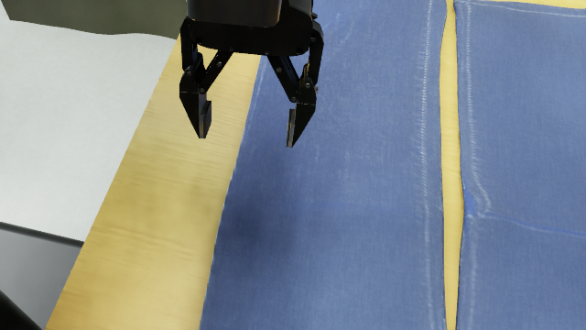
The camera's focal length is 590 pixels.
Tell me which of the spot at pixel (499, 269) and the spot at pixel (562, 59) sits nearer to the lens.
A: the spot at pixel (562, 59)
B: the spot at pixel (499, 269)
B
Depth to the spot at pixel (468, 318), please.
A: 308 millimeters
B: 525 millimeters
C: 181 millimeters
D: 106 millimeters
B
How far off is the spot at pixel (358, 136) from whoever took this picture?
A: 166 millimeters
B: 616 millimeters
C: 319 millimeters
B
